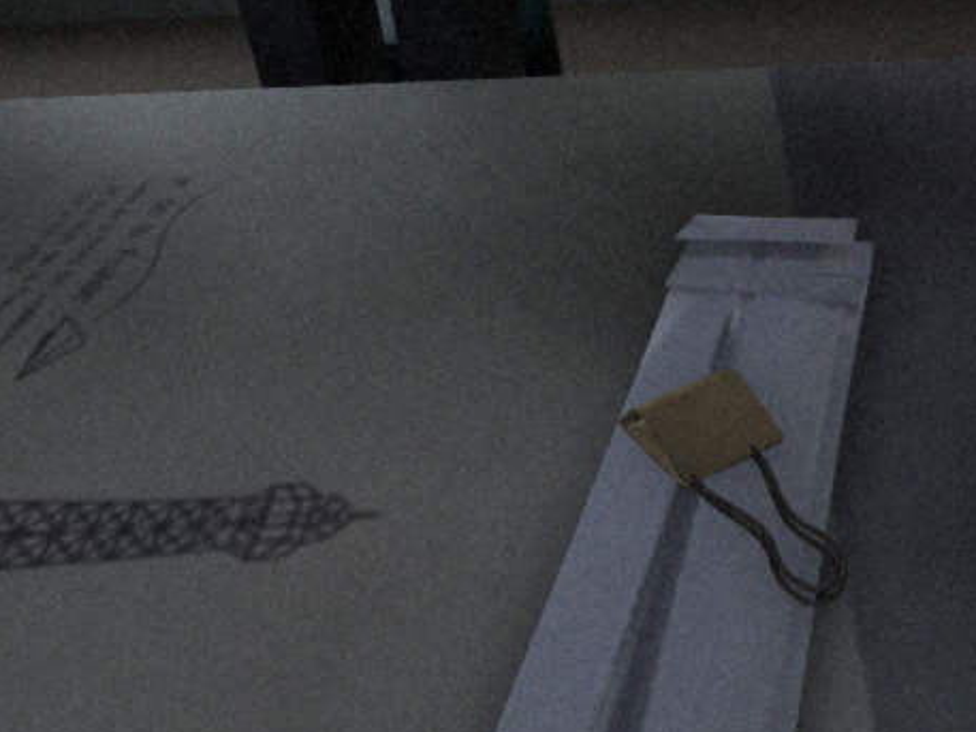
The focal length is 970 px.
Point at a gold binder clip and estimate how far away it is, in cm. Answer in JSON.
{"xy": [667, 430], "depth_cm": 21.1}
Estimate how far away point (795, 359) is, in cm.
24.1
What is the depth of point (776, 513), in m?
0.203
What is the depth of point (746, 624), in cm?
18.1
